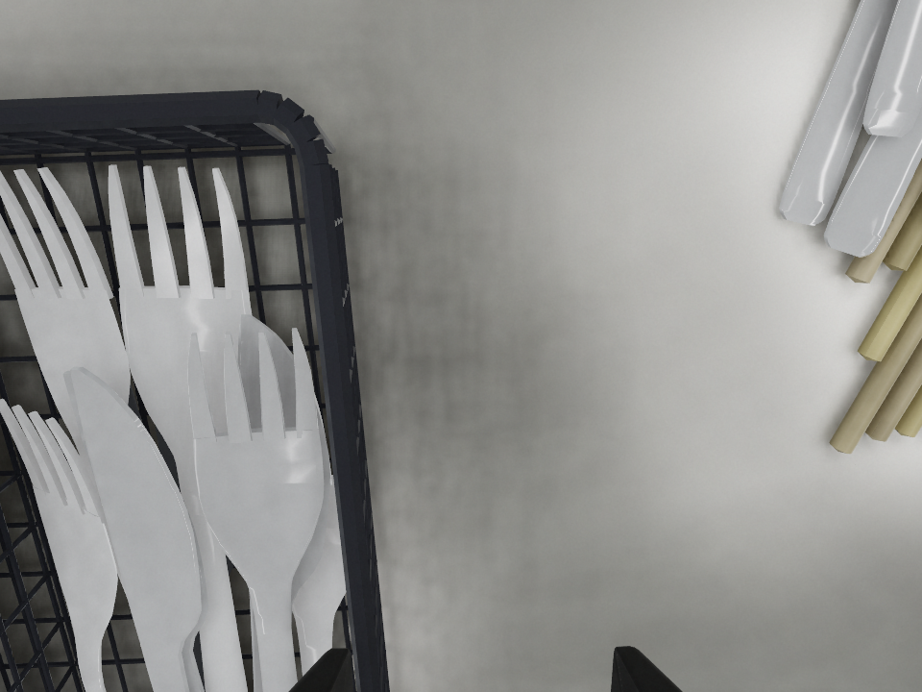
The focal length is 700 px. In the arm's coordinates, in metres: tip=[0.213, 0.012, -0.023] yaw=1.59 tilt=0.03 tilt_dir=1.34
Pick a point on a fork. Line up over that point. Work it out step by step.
Fork: pixel (54, 491)
Spot straight below the gripper: (467, 448)
Offset right in the image ≈ -0.096 m
Offset up in the image ≈ -0.004 m
Image right, in the arm's axes = (cos(yaw), sin(yaw)) = (cos(1.59), sin(1.59)) = (-0.019, 1.000)
Image up, in the arm's axes = (-sin(yaw), cos(yaw)) = (-1.000, -0.019)
Move = offset right × image right + offset up × image up = -0.096 × (-0.019, 1.000) + (-0.004) × (-1.000, -0.019) = (0.006, -0.096) m
Goal = tip + move = (0.213, 0.012) + (0.006, -0.096) = (0.219, -0.084) m
Distance to move = √(0.006² + (-0.096)²) = 0.096 m
Lined up to begin with (within 0.02 m)? 0.096 ≥ 0.02, so no
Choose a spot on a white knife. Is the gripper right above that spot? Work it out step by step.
White knife: pixel (127, 448)
Spot straight below the gripper: (467, 448)
Offset right in the image ≈ -0.072 m
Offset up in the image ≈ 0.013 m
Image right, in the arm's axes = (cos(yaw), sin(yaw)) = (cos(1.59), sin(1.59)) = (-0.019, 1.000)
Image up, in the arm's axes = (-sin(yaw), cos(yaw)) = (-1.000, -0.019)
Move = offset right × image right + offset up × image up = -0.072 × (-0.019, 1.000) + 0.013 × (-1.000, -0.019) = (-0.012, -0.072) m
Goal = tip + move = (0.213, 0.012) + (-0.012, -0.072) = (0.201, -0.060) m
Distance to move = √((-0.012)² + (-0.072)²) = 0.073 m
Lined up (within 0.02 m)? 0.073 ≥ 0.02, so no
